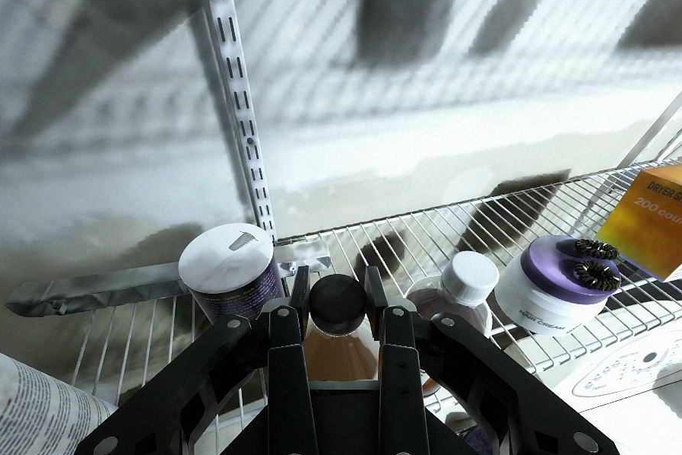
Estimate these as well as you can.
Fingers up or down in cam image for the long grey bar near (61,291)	Down.
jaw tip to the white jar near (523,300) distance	290 mm.
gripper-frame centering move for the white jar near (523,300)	Right by 228 mm / down by 118 mm.
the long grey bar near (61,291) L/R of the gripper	Left.
